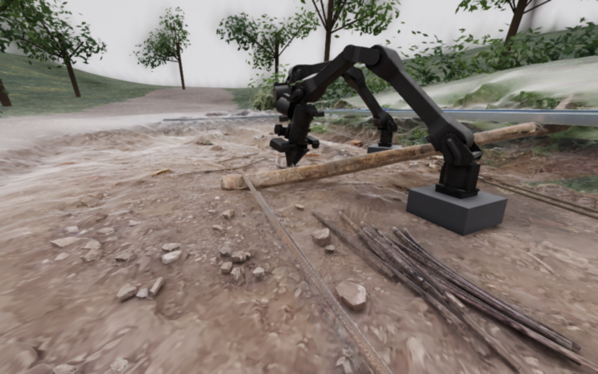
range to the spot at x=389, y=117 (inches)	48.9
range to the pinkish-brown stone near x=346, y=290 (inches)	14.5
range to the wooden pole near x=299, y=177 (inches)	32.2
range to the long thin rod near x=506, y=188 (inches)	32.3
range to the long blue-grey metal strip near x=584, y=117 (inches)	36.4
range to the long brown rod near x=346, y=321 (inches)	10.2
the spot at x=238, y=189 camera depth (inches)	30.5
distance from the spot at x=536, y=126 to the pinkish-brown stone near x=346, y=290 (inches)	45.1
